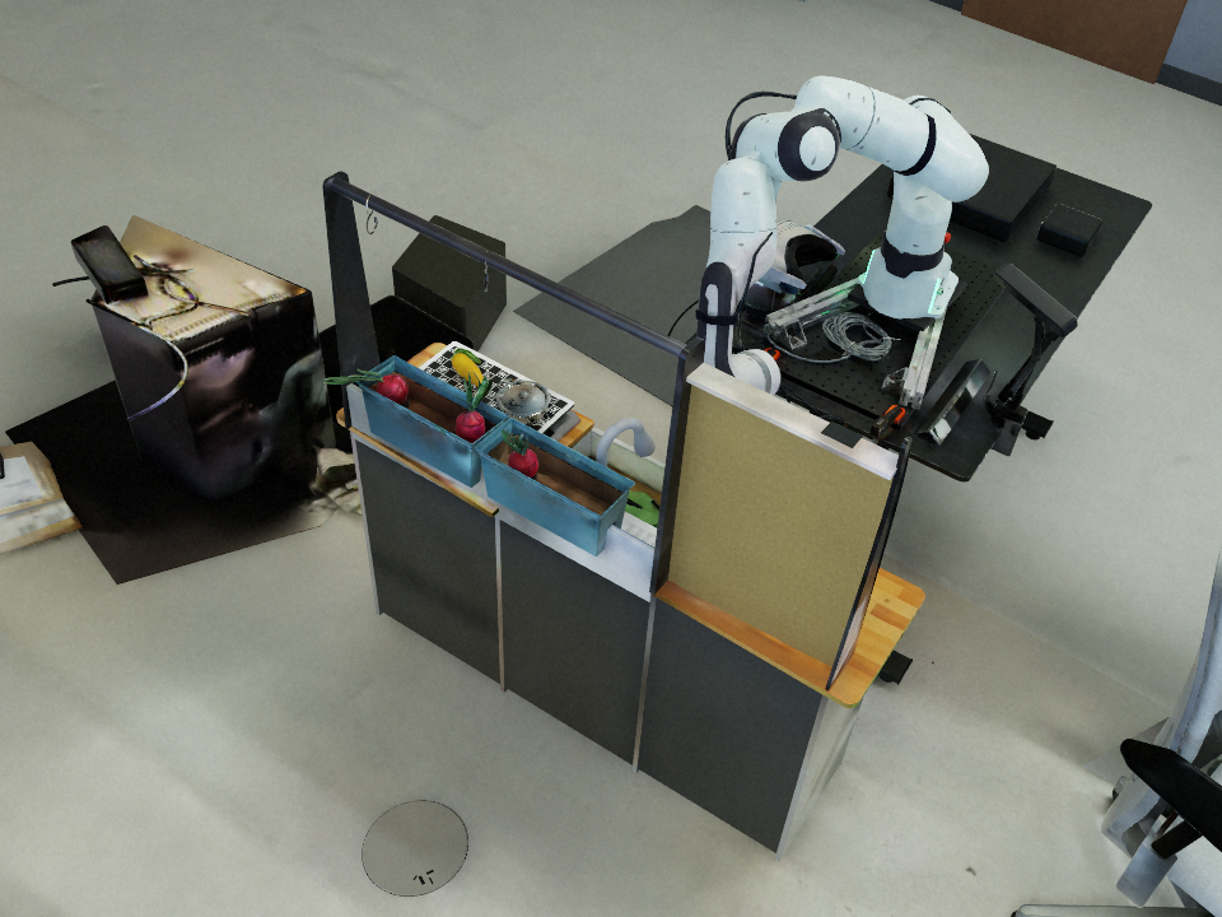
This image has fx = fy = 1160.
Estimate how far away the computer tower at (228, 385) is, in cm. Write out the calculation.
Actual size: about 60.3 cm
Endpoints: (176, 233), (262, 481)
Size in the image = sqrt((262 - 176)^2 + (481 - 233)^2) = 262 px
Distance = focal length * actual size / size in the image = 1160 * 60.3 / 262 = 267.0 cm
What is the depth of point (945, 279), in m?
2.343
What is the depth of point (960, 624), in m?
2.750
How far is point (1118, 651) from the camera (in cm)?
274.9
